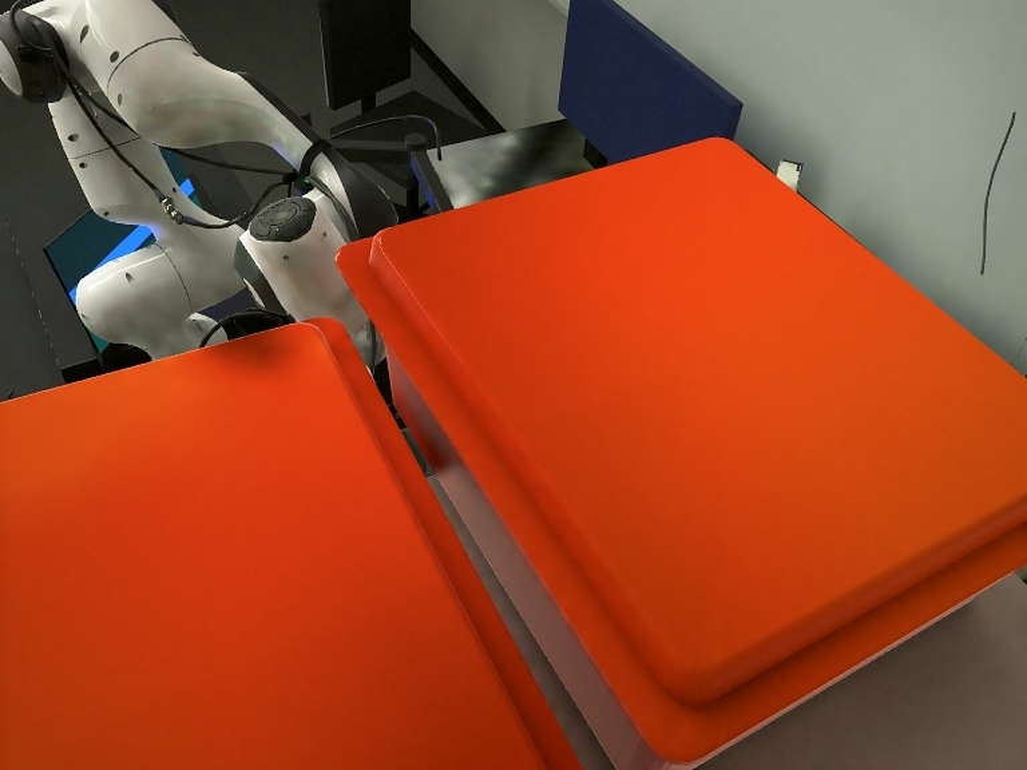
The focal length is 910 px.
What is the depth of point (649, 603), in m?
0.472
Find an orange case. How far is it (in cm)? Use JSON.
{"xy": [800, 475], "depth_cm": 53.7}
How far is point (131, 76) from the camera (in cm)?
96.1
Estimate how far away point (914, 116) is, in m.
2.233
